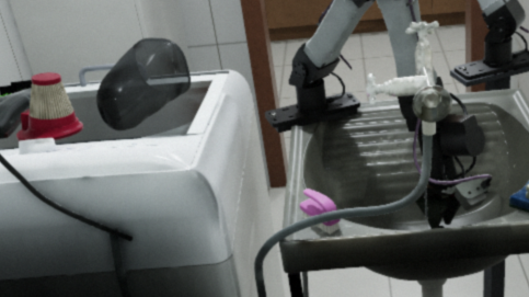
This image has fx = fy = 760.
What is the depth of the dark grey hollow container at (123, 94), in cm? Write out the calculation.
Physical size ~ 12.7 cm
Edge pixels: (122, 57), (159, 110)
Apparent size = sqrt((159 - 122)**2 + (110 - 57)**2) = 65 px
Distance = focal length * physical size / apparent size = 760 * 12.7 / 65 = 148.5 cm
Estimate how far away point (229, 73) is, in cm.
173.1
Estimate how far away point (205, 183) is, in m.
1.212
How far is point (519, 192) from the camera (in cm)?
129.0
